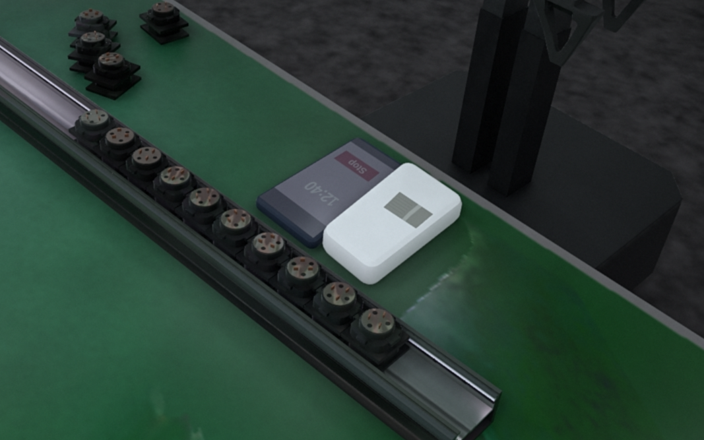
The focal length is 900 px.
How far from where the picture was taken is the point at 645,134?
2.405m

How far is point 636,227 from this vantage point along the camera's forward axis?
173.7cm

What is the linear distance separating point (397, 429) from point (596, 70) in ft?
6.994

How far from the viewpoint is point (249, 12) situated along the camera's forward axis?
9.000ft

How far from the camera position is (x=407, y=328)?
740mm

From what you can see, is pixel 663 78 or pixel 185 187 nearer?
pixel 185 187

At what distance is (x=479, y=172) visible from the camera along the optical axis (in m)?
1.828

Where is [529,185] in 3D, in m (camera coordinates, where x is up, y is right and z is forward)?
(0.070, 0.356, 1.810)

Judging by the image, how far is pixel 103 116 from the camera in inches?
35.15

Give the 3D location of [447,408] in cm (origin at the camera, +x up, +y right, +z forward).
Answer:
(-14.6, 7.4, 70.0)

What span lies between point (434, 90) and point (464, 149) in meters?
0.290

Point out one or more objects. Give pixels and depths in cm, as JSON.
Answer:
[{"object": "long rail", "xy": [436, 390], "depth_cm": 71.3}, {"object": "white power bank", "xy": [398, 200], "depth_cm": 88.4}]

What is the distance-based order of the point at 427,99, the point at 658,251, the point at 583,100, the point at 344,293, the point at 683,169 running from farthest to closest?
the point at 583,100 → the point at 683,169 → the point at 427,99 → the point at 658,251 → the point at 344,293

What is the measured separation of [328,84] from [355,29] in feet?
1.066

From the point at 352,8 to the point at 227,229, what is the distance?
2139 millimetres

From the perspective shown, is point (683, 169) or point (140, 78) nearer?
point (140, 78)

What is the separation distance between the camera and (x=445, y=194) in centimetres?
89.7

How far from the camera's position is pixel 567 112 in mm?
2458
